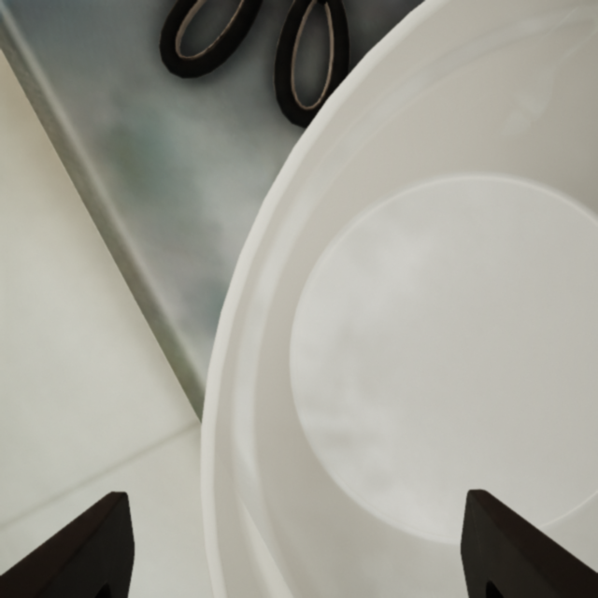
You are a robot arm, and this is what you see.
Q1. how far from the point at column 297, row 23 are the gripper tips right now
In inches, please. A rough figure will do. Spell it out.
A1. twelve inches

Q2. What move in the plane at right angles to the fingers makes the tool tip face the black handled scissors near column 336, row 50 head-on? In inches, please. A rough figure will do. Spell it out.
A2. right one inch, up two inches

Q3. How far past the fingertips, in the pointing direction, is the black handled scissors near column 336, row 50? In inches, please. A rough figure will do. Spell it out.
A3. twelve inches

